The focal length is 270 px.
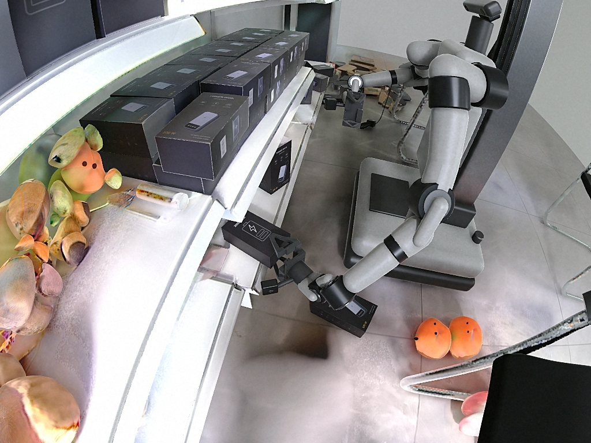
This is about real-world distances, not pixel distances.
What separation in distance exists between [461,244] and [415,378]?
1.511 feet

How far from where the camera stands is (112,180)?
405 millimetres

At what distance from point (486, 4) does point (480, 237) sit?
0.70 meters

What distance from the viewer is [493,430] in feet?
0.74

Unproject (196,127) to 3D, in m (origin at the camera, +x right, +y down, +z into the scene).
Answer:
(-0.157, -0.149, 0.397)

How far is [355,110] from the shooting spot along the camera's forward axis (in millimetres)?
941

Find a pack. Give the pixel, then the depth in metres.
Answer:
(239, 52), 0.670 metres

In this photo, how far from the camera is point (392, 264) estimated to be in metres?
0.53

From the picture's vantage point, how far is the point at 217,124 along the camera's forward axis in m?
0.41

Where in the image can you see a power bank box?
(199, 117)

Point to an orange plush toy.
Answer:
(468, 332)

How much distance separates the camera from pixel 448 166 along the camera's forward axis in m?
0.46

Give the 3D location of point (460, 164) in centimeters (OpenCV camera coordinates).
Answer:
(48.2, -16.6, 68.5)

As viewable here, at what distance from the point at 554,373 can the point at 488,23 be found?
0.74m

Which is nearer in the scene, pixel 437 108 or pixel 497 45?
pixel 437 108

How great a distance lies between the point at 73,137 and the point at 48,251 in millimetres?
186

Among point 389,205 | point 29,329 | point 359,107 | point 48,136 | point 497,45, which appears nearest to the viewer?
point 29,329

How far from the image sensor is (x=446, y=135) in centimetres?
43.9

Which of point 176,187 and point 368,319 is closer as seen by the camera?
point 176,187

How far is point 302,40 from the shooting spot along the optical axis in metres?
0.88
